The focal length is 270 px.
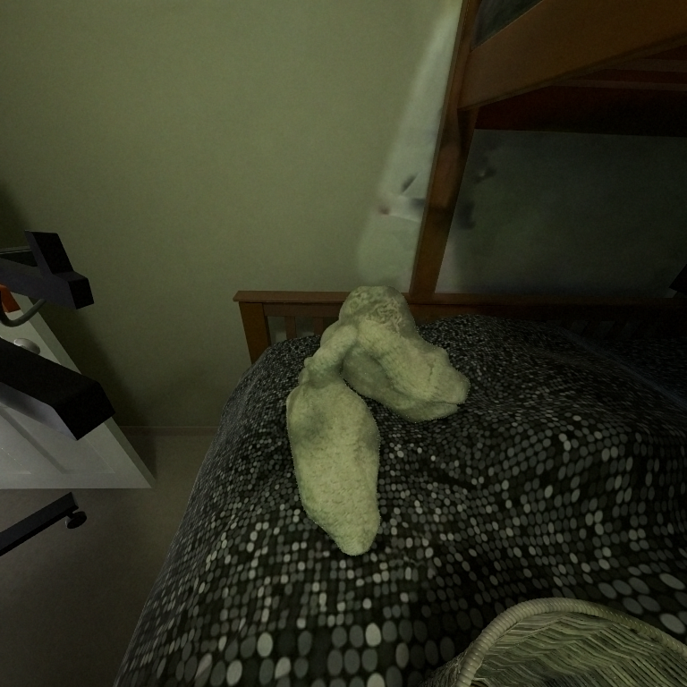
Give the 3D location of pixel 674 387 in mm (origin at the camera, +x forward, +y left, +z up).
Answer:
(807, -977, -130)

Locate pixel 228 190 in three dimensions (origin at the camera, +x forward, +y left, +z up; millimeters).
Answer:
(849, 356, 473)

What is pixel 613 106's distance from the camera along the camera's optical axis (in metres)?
0.64

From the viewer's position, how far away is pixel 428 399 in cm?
61.7

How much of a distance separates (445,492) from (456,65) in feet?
2.93

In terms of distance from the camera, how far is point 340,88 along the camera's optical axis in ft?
2.35

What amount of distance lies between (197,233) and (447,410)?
0.94 metres

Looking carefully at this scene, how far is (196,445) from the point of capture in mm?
1475

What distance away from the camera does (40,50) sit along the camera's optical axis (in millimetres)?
668

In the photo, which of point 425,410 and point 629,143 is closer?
point 425,410

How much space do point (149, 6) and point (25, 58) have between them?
1.143ft

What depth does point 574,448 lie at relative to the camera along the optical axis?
1.605 ft

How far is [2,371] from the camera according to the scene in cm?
13.5

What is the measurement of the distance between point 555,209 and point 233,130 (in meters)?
1.02

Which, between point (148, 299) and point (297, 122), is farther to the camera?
point (148, 299)

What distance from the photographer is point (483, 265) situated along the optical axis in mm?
1002

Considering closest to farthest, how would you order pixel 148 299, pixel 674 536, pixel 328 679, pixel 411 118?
pixel 328 679, pixel 674 536, pixel 411 118, pixel 148 299
